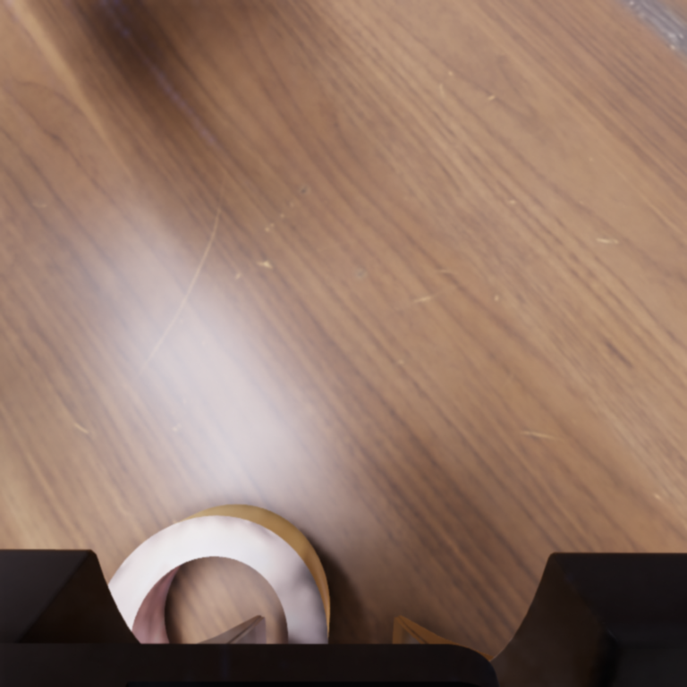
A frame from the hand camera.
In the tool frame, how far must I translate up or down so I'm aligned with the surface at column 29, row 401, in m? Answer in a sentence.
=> The up/down offset of the surface at column 29, row 401 from the tool axis, in the tool frame, is 0.056 metres up.
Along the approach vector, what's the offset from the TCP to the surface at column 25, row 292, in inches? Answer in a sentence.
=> To be level with the surface at column 25, row 292, the gripper must still advance 2.9 inches.
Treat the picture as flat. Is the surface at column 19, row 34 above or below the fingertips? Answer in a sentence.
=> In the picture, the surface at column 19, row 34 is above the fingertips.
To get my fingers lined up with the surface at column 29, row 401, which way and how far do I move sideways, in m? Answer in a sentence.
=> The TCP must translate sideways to align with the surface at column 29, row 401, by 0.116 metres to the left.
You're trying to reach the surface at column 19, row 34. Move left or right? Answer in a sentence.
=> Measured against the claw, the surface at column 19, row 34 lies left.
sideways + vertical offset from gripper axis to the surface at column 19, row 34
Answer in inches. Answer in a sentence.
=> To center the surface at column 19, row 34 on the tool axis, the gripper moves 5.8 inches to the left and 8.1 inches up.
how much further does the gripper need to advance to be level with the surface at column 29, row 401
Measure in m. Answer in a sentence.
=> The forward offset of the surface at column 29, row 401 from the gripper's fingertips along the approach axis is 0.050 metres.
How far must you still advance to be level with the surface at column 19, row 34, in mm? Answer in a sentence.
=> Projected onto the approach axis, the distance from the fingertips to the surface at column 19, row 34 comes to 138 millimetres.
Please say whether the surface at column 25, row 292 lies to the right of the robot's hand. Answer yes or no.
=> No.
